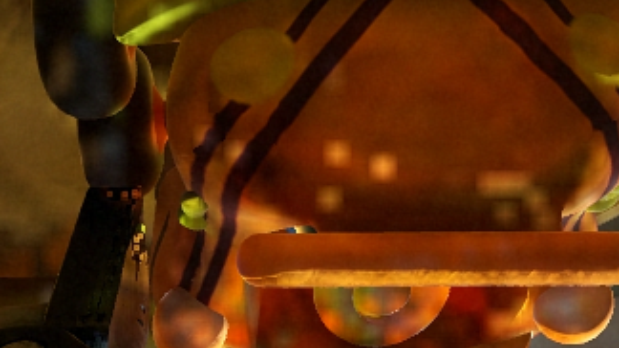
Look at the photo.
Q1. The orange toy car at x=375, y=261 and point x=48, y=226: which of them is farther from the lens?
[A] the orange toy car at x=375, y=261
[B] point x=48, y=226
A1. B

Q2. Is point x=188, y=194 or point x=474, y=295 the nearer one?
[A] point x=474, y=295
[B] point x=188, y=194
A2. B

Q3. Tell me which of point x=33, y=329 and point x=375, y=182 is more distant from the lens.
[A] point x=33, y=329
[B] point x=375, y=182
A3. B

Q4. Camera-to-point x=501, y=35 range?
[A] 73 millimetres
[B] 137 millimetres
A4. B

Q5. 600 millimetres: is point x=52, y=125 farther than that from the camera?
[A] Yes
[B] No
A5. B

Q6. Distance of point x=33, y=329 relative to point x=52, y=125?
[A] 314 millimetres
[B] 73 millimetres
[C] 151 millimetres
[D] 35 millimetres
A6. C

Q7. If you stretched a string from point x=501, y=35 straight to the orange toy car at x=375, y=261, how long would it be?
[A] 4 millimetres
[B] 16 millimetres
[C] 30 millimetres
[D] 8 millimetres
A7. C

